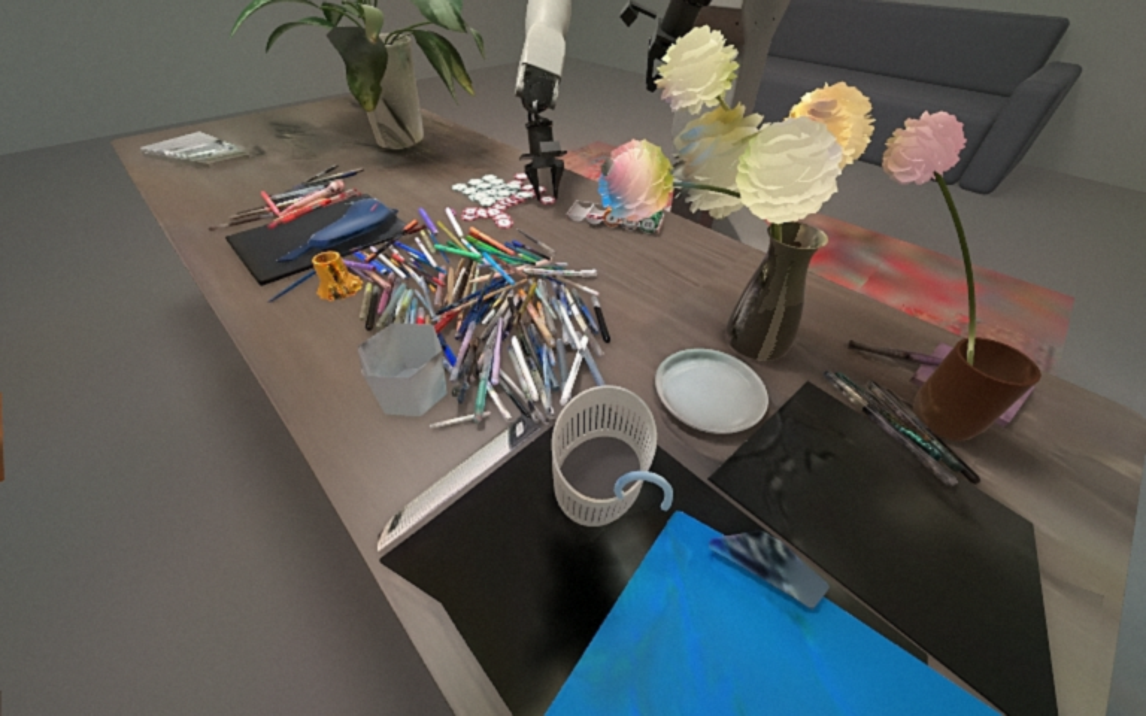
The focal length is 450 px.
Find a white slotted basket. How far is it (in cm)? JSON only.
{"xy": [588, 469], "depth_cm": 54.8}
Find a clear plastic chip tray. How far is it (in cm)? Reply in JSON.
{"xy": [575, 215], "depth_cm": 100.2}
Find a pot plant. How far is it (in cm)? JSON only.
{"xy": [379, 78], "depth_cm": 110.0}
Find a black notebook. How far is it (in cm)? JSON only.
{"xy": [263, 267], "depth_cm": 84.8}
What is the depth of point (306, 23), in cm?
115.3
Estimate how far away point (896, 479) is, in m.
0.542
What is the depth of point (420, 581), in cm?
45.4
